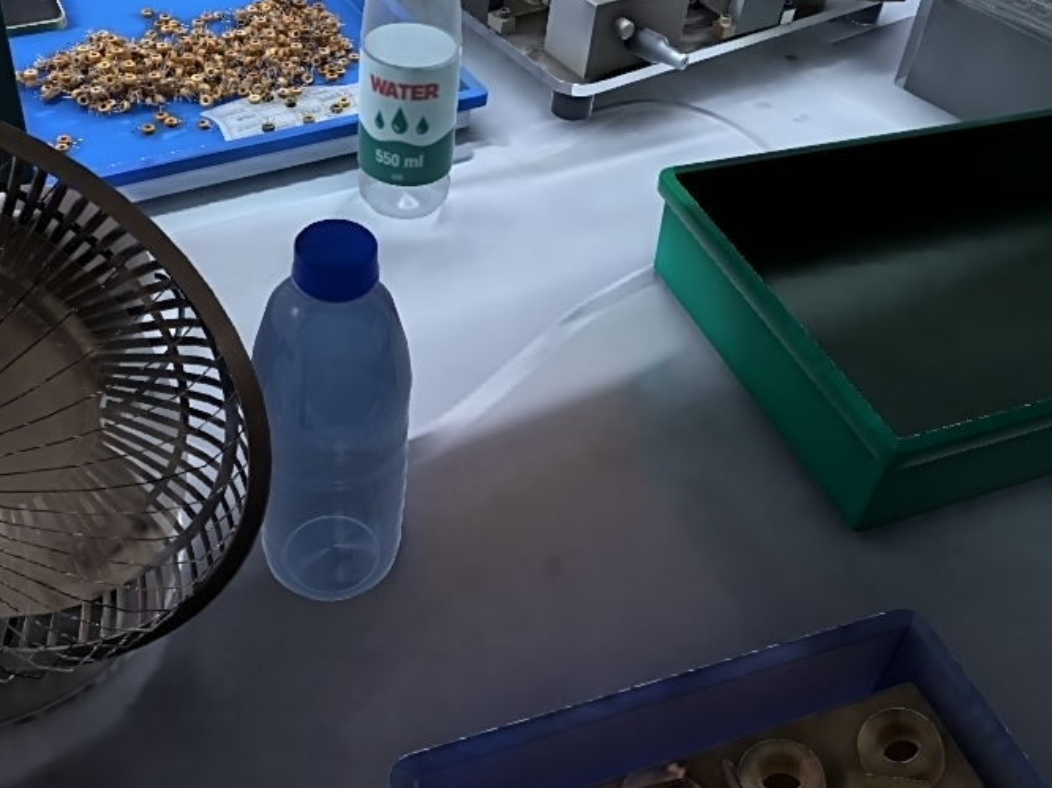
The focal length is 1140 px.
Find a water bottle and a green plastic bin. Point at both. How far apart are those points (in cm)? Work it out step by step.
Water bottle: at (394, 155), depth ~ 76.1 cm
Green plastic bin: at (928, 382), depth ~ 71.9 cm
Offset across the image ~ 37.2 cm
Depth offset = 76.1 - 71.9 = 4.2 cm
Total distance = sqrt(offset across the image**2 + depth offset**2) = sqrt(37.2**2 + 4.2**2) = 37.4 cm
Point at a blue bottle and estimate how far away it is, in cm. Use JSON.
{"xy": [353, 322], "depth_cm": 45.7}
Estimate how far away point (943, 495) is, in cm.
63.2
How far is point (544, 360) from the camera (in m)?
0.71
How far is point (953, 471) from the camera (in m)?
0.62
